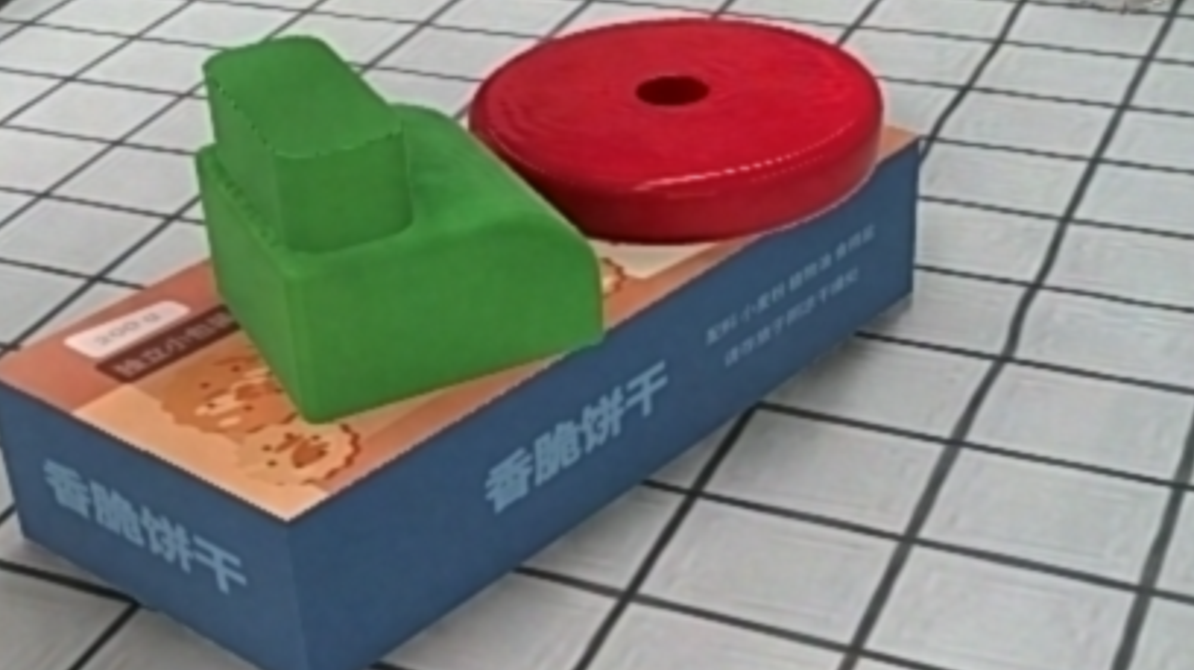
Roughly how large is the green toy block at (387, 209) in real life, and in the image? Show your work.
Real size: about 6.7 cm
Edge pixels: (344, 61), (440, 388)
Size in the image = sqrt((440 - 344)^2 + (388 - 61)^2) = 341 px
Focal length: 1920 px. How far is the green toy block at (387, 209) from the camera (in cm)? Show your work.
Distance = focal length * real size / size in the image = 1920 * 6.7 / 341 = 37.7 cm
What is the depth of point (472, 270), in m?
0.370
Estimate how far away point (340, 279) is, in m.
0.359
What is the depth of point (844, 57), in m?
0.461
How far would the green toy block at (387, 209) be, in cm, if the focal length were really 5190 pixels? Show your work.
Distance = focal length * real size / size in the image = 5190 * 6.7 / 341 = 102.0 cm
